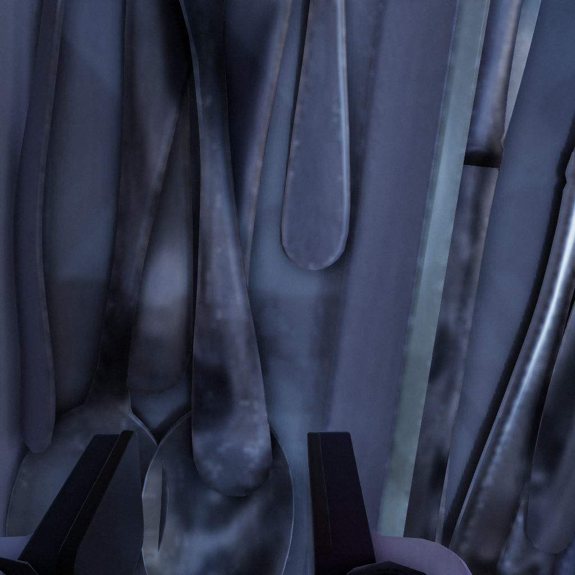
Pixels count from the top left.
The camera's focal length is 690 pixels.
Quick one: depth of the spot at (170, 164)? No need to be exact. The spot at (170, 164) lies at roughly 15 cm from the camera.
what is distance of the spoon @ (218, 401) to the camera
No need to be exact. The distance from the camera to the spoon @ (218, 401) is 16 cm.
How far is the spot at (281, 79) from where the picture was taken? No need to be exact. The spot at (281, 79) has a depth from the camera of 16 cm.
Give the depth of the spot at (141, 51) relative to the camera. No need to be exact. Relative to the camera, the spot at (141, 51) sits at a depth of 15 cm.
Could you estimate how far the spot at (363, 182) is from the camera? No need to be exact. The spot at (363, 182) is at a depth of 16 cm.
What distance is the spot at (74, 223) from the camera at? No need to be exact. The distance between the lens and the spot at (74, 223) is 16 cm.
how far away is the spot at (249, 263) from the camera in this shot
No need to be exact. The spot at (249, 263) is at a depth of 16 cm.
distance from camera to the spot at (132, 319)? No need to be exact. Looking through the camera, the spot at (132, 319) is about 16 cm away.
